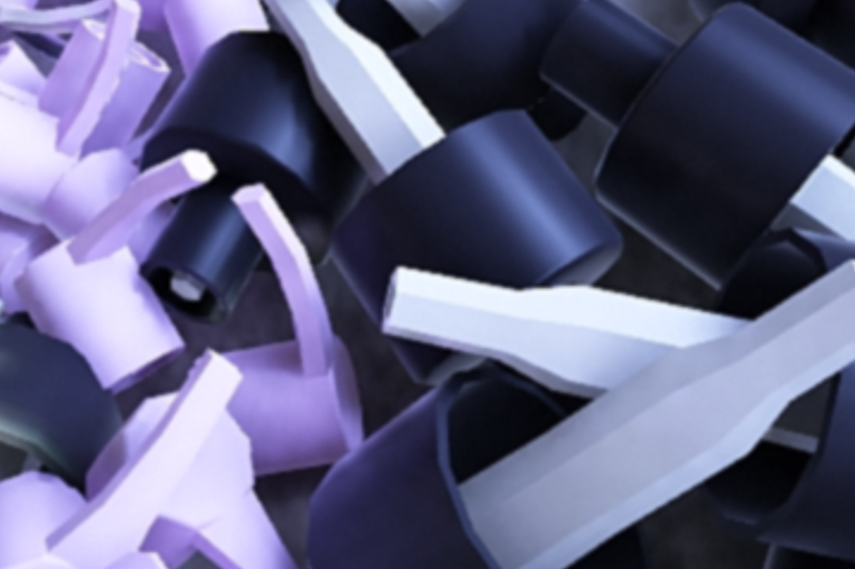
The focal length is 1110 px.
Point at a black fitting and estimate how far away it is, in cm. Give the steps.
Location: (760, 110)
Opposite edges: (705, 278), (840, 62)
Span in the image = √((840 − 705)² + (278 − 62)²) = 255 px
True span ≈ 2.9 cm
Depth = focal length × true span / span in the image = 1110 × 2.9 / 255 = 12.6 cm
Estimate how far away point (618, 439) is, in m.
0.099
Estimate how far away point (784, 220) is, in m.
0.131
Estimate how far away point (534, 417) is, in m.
0.121
